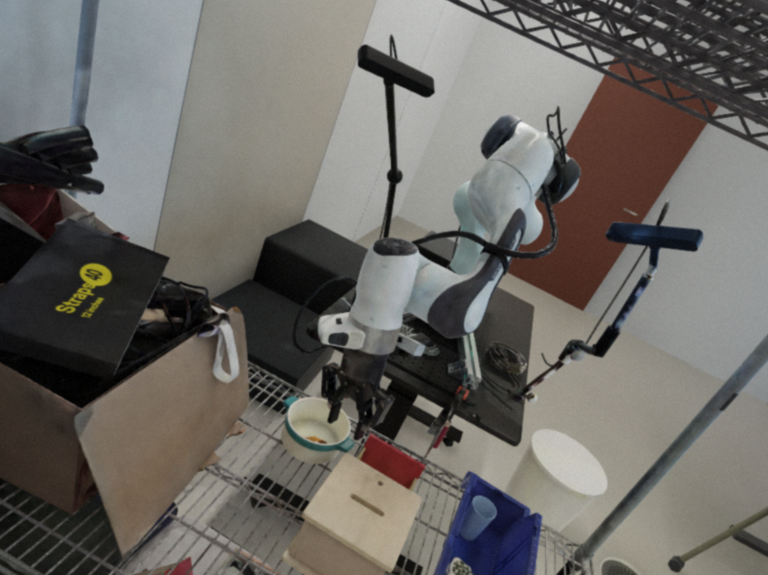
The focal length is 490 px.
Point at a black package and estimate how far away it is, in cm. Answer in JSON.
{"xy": [71, 305], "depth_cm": 64.6}
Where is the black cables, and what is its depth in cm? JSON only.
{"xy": [167, 344], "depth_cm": 73.8}
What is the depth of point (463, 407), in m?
1.217
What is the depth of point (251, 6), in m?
1.451
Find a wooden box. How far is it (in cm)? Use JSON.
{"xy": [335, 529], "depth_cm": 69.4}
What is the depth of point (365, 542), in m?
0.696
